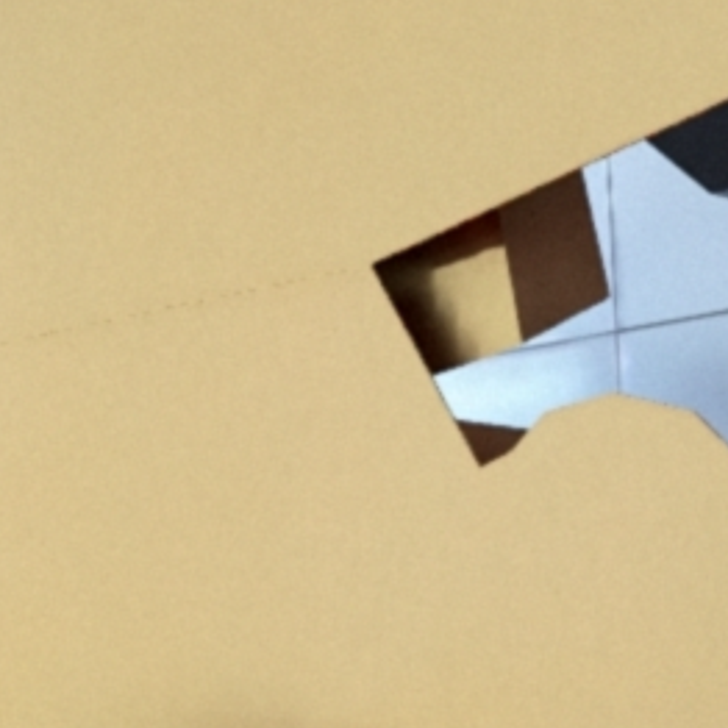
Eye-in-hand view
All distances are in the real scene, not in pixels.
> how far is it the spot at (204,457) to the spot at (104,493)
Tell me briefly.
23 mm
> Along the viewing direction, how far away is the spot at (343,618)? Answer in a sentence.
That's 102 mm.
> what is distance of the spot at (457,443) to the camera
Tell me briefly.
92 mm, roughly.
> Checking: how far is the spot at (515,295) from my camera right now? Tell me briefly.
Close to 98 mm.
